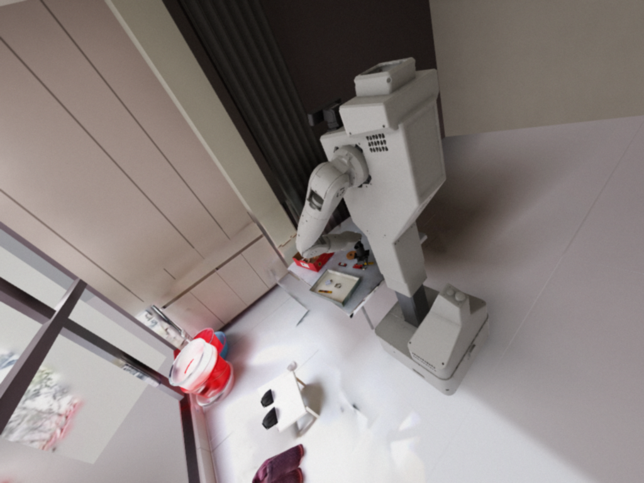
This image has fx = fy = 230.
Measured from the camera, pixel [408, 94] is 0.635 m away.
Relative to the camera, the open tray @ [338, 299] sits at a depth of 1.481 m.
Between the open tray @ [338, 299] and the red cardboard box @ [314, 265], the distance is 0.360 m.
